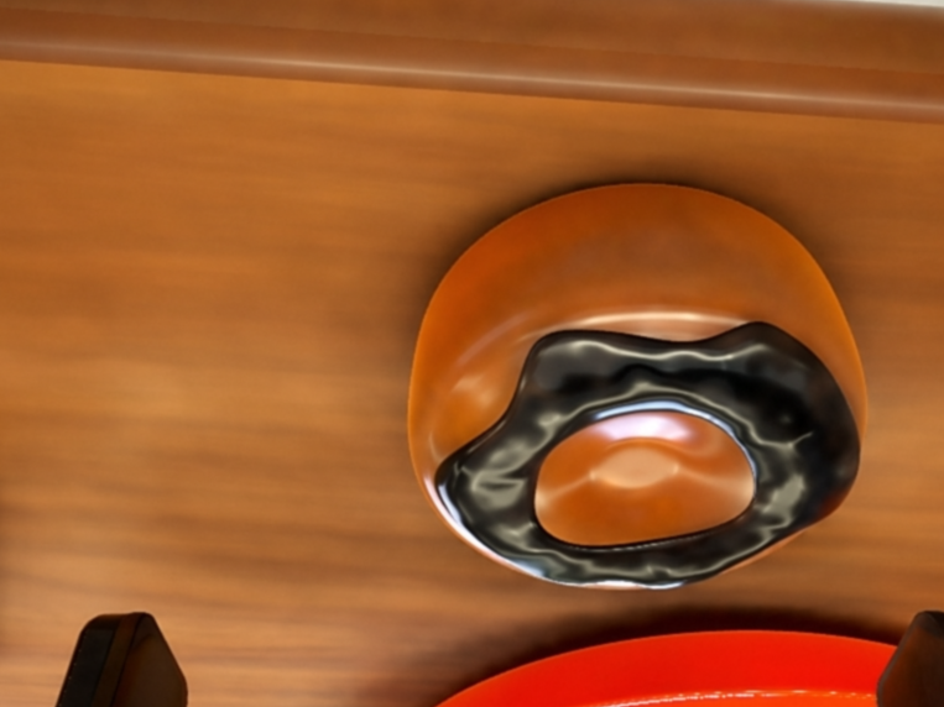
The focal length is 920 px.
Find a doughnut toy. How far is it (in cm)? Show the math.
Location: (713, 362)
Opposite edges: (409, 386), (866, 386)
Apparent span = 866 - 409 = 457 px
Physical span ≈ 5.4 cm
Depth = focal length · physical span / apparent span = 920 · 5.4 / 457 = 10.9 cm
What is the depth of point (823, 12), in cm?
11.2
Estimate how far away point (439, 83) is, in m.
0.11
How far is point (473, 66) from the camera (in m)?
0.11
